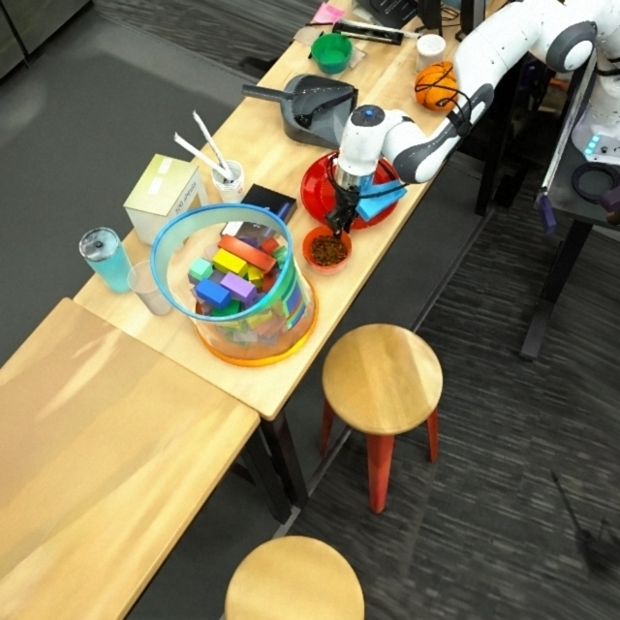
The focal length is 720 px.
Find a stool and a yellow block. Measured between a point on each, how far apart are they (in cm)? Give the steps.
Stool: pixel (394, 370), depth ≈ 196.1 cm
Yellow block: pixel (226, 265), depth ≈ 151.9 cm
Offset in the image plane ≈ 48.5 cm
Depth offset = 196.1 − 151.9 = 44.2 cm
Total distance = √(offset in the image plane² + depth offset²) = √(48.5² + 44.2²) = 65.6 cm
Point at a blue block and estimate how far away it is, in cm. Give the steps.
Location: (209, 288)
Opposite edges: (197, 284), (229, 302)
Size in pixels = √((229 − 197)² + (302 − 284)²) = 37 px
True size ≈ 7.6 cm
Depth = focal length × true size ÷ size in pixels = 720 × 7.6 ÷ 37 = 147.9 cm
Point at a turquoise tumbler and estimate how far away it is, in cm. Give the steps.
Location: (97, 251)
Opposite edges: (94, 270), (124, 250)
Size in pixels = √((124 − 94)² + (270 − 250)²) = 36 px
True size ≈ 8.3 cm
Depth = focal length × true size ÷ size in pixels = 720 × 8.3 ÷ 36 = 166.0 cm
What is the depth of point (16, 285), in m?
3.003
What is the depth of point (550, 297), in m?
2.685
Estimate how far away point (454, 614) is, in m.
2.284
